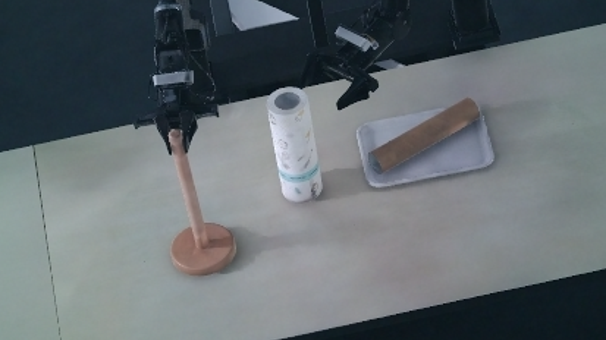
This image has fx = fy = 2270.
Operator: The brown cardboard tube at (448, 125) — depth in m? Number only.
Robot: 4.61
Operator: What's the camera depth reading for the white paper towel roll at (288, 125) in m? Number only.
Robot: 4.42
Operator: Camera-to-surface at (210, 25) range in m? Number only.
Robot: 5.11
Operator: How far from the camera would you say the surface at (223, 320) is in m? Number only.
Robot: 4.37
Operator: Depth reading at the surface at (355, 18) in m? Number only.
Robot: 4.92
